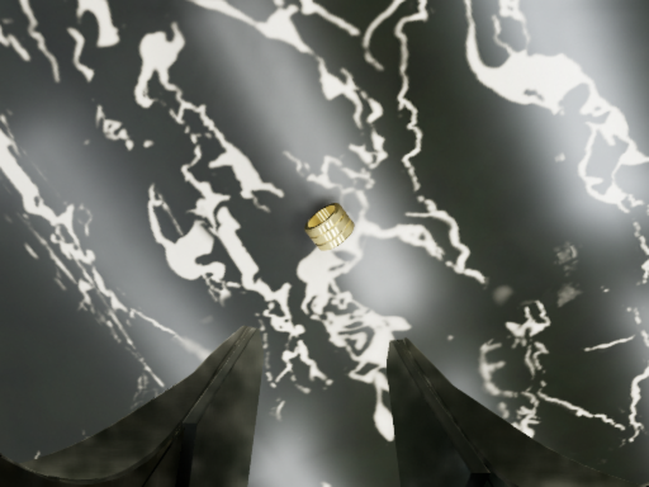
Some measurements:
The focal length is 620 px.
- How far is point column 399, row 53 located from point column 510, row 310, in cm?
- 9.0 centimeters
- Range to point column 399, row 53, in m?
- 0.168 meters
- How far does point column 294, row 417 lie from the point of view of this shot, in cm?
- 22.4 centimeters
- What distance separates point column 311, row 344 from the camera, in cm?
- 21.0 centimeters
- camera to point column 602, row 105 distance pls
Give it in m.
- 0.173 meters
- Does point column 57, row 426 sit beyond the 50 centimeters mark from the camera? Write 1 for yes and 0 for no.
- 0
